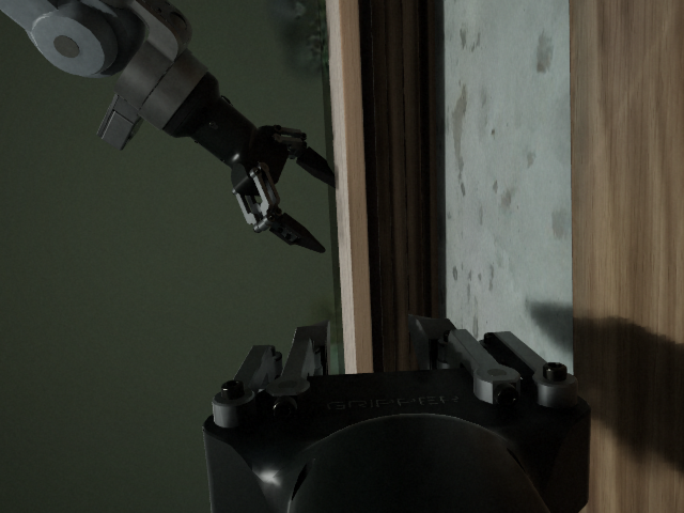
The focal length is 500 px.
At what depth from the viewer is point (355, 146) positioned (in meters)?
0.389

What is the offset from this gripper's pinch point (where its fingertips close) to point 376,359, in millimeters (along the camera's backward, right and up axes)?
(-233, 20, -67)

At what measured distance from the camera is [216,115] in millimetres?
459

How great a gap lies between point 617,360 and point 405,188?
30.7cm

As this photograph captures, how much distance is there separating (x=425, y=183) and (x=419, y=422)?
391mm

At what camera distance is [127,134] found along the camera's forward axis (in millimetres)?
483

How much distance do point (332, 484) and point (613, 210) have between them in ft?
0.471

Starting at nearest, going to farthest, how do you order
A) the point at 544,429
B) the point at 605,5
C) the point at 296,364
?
the point at 544,429
the point at 296,364
the point at 605,5

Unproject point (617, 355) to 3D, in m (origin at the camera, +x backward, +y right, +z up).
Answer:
(-0.177, 0.097, -0.035)

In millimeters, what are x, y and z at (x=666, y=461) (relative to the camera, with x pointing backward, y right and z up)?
(-155, 101, -63)

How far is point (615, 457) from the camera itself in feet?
0.597

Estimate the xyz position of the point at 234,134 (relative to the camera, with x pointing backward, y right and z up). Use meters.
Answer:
(-0.467, -0.101, 0.115)

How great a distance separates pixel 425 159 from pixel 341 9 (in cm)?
15.1

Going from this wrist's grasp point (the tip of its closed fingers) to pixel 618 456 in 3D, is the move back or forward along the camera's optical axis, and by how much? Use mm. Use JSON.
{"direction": "back", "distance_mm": 56}

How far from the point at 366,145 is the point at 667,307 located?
310 millimetres

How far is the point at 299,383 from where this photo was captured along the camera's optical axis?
0.124 m

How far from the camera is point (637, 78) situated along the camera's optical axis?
0.157 m

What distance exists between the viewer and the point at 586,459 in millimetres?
116

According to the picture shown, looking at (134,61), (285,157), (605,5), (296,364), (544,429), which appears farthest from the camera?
(285,157)

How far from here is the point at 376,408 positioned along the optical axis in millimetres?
122

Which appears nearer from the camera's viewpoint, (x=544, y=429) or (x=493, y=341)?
(x=544, y=429)

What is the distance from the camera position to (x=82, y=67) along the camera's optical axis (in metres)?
0.418

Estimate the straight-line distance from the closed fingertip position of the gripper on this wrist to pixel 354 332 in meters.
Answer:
0.193

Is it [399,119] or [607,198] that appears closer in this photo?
[607,198]

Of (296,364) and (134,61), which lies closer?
(296,364)

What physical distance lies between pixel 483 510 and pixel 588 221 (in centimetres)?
15.1

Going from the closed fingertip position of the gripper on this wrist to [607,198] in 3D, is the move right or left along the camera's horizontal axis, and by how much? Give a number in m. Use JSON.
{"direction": "right", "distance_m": 0.081}
